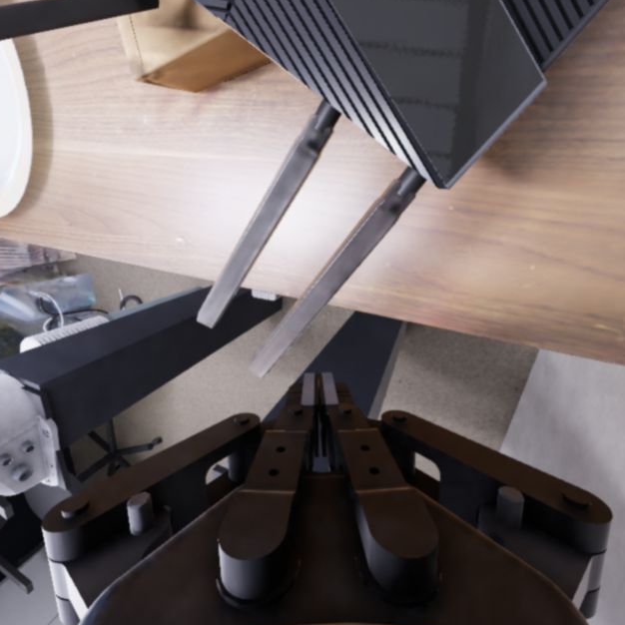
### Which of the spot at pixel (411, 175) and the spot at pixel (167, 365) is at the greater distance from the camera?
the spot at pixel (167, 365)

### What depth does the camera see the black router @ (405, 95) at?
around 13 centimetres

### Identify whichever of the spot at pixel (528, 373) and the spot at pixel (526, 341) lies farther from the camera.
the spot at pixel (528, 373)

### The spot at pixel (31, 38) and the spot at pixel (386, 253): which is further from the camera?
the spot at pixel (31, 38)

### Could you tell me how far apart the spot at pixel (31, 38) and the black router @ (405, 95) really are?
around 39 centimetres

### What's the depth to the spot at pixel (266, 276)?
around 28 centimetres

